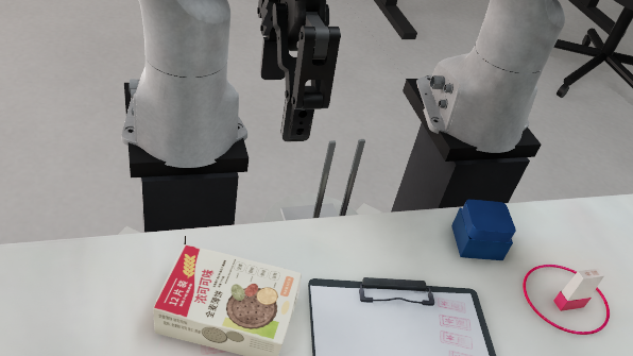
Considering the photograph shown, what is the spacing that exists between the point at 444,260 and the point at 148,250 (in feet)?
1.30

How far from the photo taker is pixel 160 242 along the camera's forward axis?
0.78 m

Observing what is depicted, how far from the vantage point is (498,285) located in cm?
81.8

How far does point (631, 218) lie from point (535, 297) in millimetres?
273

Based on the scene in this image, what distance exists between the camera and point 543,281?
32.94 inches

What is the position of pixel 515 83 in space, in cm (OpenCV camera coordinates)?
(30.1, -14.2, 94.2)

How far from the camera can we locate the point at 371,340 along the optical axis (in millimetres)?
710

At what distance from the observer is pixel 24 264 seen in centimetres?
71.9

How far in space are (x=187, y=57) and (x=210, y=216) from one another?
0.895 feet

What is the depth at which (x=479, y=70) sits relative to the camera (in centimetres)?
95.9

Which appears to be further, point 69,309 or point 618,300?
point 618,300

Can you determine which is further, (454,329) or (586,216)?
(586,216)

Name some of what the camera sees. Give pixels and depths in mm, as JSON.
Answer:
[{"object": "blue block", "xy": [471, 233], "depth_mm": 821}]

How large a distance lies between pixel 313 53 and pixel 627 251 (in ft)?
2.33

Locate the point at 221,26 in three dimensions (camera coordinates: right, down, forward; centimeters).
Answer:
(-11.9, -18.9, 76.7)

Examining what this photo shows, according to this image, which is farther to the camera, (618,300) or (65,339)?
(618,300)

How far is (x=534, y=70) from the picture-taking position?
3.068ft

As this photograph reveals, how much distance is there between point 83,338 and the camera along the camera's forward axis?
2.155ft
